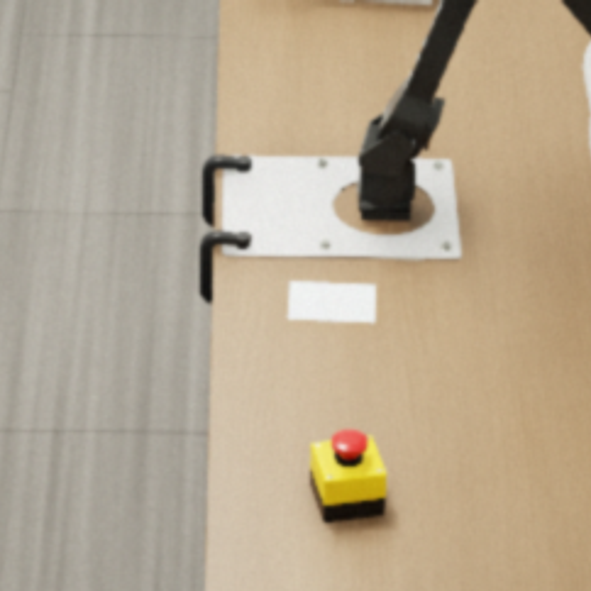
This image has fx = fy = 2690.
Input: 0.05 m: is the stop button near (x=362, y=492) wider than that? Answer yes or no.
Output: yes
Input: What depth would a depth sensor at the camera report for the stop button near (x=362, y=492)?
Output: 2.8 m
